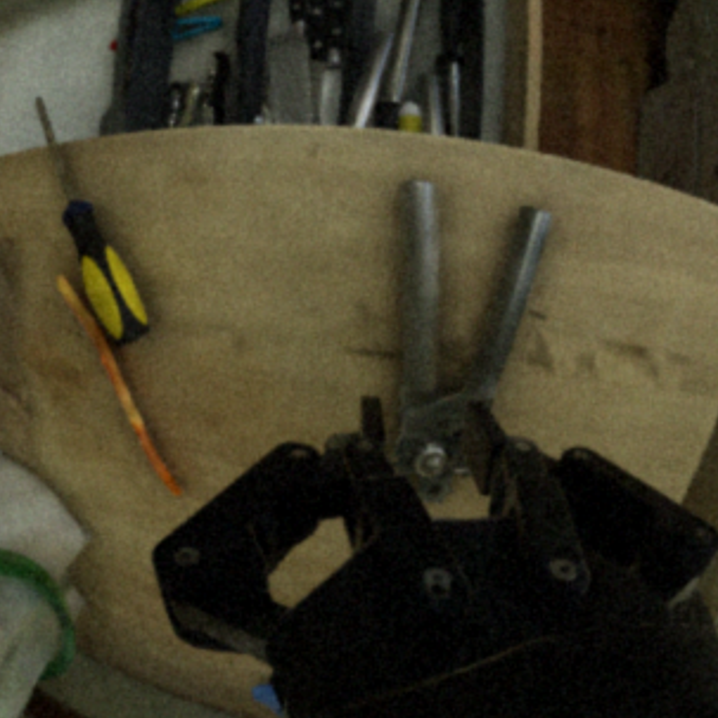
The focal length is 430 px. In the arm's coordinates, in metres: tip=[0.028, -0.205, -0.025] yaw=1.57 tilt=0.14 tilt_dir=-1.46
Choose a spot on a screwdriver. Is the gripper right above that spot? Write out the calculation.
Screwdriver: at (95, 254)
Spot straight below the gripper: (419, 379)
Offset right in the image ≈ -0.186 m
Offset up in the image ≈ 0.058 m
Image right, in the arm's axes = (cos(yaw), sin(yaw)) = (cos(1.57), sin(1.57)) = (0.001, 1.000)
Image up, in the arm's axes = (-sin(yaw), cos(yaw)) = (-1.000, 0.001)
Move = offset right · image right + offset up · image up = -0.186 · (0.001, 1.000) + 0.058 · (-1.000, 0.001) = (-0.058, -0.186) m
Goal = tip + move = (0.028, -0.205) + (-0.058, -0.186) = (-0.030, -0.391) m
Length of the move = √((-0.058)² + (-0.186)²) = 0.195 m
Lined up (within 0.02 m)? 0.195 ≥ 0.02, so no
